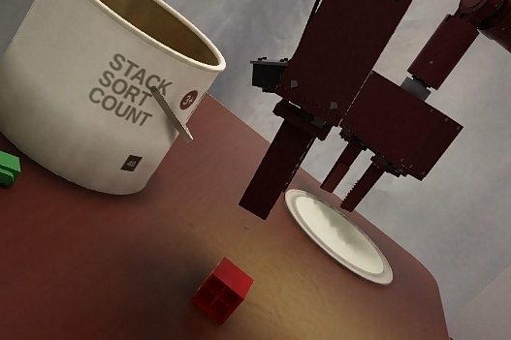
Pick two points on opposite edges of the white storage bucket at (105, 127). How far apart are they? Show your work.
True size ≈ 16.3 cm
Edges: (16, 33), (187, 129)
Size in pixels = sqrt((187 - 16)^2 + (129 - 33)^2) = 196 px
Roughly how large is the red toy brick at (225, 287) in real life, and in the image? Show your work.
True size ≈ 4.8 cm
Edges: (205, 312), (241, 269)
Size in pixels = sqrt((241 - 205)^2 + (312 - 269)^2) = 56 px
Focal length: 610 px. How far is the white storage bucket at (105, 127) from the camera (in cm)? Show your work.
Depth = focal length * true size / size in pixels = 610 * 16.3 / 196 = 50.7 cm
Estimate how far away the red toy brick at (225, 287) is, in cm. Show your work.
Depth = focal length * true size / size in pixels = 610 * 4.8 / 56 = 52.3 cm
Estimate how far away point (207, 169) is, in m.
0.737
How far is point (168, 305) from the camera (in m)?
0.463
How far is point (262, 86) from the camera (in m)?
0.441
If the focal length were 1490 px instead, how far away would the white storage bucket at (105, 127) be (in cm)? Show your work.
Depth = focal length * true size / size in pixels = 1490 * 16.3 / 196 = 123.9 cm
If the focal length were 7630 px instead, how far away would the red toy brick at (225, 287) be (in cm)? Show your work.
Depth = focal length * true size / size in pixels = 7630 * 4.8 / 56 = 654.0 cm
